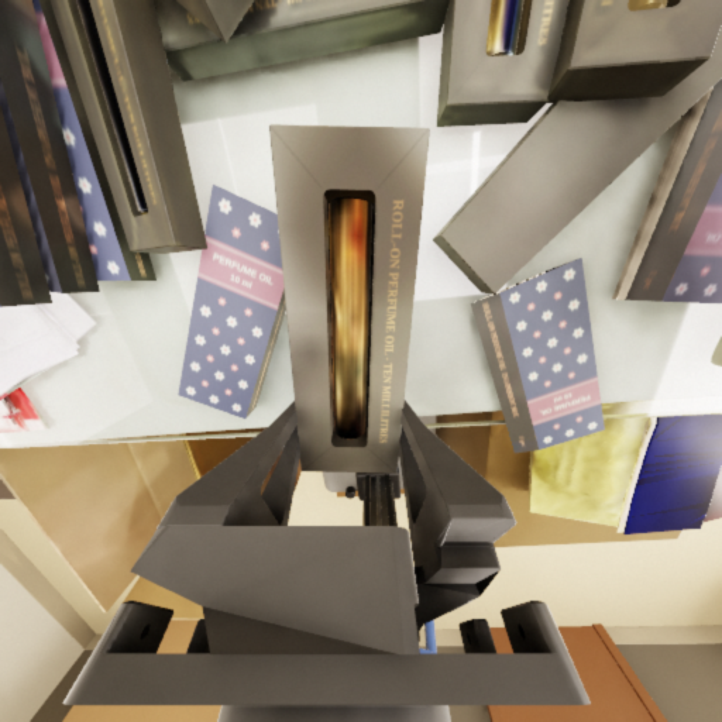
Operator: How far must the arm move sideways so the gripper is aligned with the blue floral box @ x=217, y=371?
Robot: 11.2 centimetres to the left, roughly.
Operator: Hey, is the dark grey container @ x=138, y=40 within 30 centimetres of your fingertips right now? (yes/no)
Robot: Yes
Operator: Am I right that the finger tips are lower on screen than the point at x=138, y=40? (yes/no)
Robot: Yes.
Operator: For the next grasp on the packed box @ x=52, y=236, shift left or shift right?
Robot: From what I can see, left.
